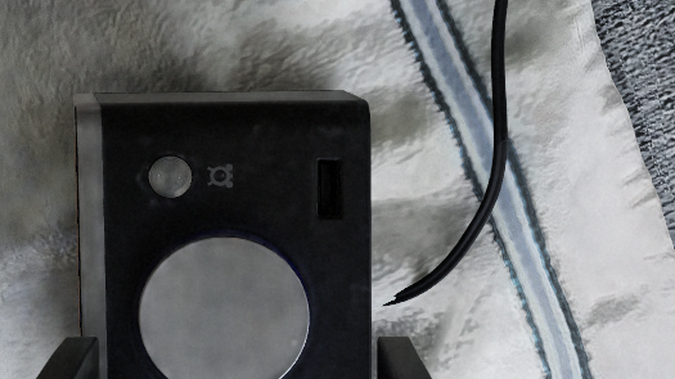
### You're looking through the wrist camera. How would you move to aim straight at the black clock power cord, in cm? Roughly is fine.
6 cm to the right, 0 cm up.

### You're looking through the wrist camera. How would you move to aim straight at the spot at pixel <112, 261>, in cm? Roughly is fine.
3 cm to the left, 2 cm up.

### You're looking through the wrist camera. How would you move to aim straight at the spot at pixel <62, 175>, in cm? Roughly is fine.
6 cm to the left, 3 cm up.

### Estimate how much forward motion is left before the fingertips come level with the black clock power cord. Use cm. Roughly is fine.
6 cm.

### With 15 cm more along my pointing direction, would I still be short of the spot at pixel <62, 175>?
No.

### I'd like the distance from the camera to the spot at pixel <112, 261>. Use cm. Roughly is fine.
18 cm.

